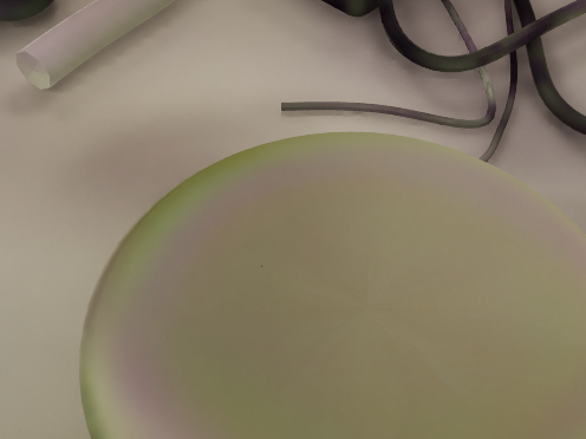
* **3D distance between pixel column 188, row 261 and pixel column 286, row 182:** 22 mm
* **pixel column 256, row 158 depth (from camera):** 138 mm
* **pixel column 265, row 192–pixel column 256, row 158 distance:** 8 mm
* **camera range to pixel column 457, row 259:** 123 mm
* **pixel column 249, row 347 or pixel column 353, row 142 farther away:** Pixel column 353, row 142
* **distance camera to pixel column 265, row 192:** 132 mm
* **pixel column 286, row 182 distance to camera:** 134 mm
